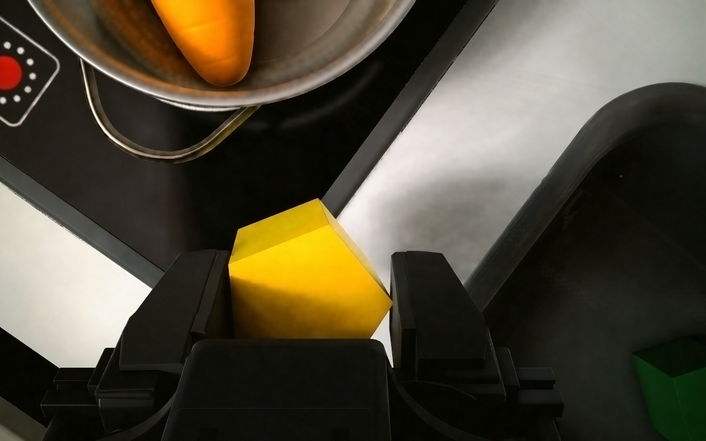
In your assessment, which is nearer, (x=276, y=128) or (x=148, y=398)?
(x=148, y=398)

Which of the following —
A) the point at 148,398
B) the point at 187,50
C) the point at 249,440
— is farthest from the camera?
the point at 187,50

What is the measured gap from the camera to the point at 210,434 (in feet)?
0.259

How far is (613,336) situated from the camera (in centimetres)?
30.2

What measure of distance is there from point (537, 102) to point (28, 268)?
19.1 centimetres

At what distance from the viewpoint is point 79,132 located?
227mm

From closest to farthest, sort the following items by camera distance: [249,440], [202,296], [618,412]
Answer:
1. [249,440]
2. [202,296]
3. [618,412]

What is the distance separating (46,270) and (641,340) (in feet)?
0.836

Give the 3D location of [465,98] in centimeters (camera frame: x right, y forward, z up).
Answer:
(4.0, 23.3, 4.4)

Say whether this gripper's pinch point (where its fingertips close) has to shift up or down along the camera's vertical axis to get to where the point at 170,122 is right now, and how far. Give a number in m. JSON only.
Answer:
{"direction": "up", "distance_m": 0.050}

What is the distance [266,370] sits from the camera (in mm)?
88

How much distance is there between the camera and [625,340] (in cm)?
30.2

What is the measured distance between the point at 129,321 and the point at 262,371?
0.177ft

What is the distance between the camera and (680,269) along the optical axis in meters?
0.300

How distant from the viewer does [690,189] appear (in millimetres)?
280

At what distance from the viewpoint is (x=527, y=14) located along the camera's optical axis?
0.232 m

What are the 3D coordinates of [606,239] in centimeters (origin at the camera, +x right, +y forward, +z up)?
(11.6, 29.8, -0.9)

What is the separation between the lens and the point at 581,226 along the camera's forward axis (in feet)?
0.976

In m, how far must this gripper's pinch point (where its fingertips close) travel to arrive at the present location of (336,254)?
0.019

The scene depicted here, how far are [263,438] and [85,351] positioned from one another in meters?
0.181

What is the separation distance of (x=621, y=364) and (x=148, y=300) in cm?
24.0

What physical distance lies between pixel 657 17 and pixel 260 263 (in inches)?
6.90

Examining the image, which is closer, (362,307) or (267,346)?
(267,346)

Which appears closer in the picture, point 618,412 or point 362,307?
point 362,307

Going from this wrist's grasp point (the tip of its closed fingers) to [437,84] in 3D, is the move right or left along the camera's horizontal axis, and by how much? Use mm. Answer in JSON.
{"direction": "right", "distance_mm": 40}

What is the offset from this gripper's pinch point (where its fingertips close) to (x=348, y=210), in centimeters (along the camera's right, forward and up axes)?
(0.9, 7.0, 1.9)

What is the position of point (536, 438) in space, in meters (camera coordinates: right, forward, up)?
(0.033, 0.119, -0.040)
